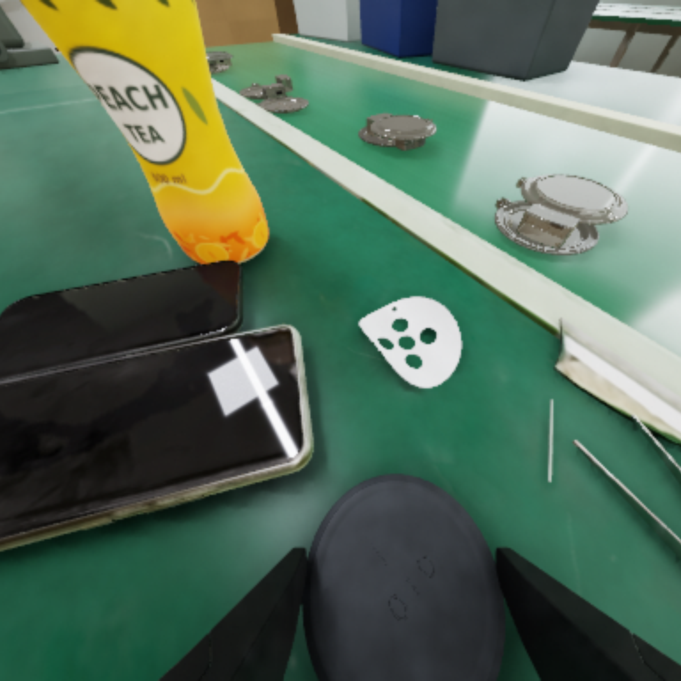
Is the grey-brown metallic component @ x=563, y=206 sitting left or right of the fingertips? right
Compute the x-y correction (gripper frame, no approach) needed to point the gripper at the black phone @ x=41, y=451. left 15.1 centimeters and up 2.7 centimeters
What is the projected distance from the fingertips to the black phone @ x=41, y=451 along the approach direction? approximately 2.6 centimeters
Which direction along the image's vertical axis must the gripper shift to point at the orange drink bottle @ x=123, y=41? up
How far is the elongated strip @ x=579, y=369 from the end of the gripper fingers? approximately 13.6 centimeters
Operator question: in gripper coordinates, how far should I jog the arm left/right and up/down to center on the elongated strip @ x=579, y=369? right 10.8 centimeters and up 5.9 centimeters
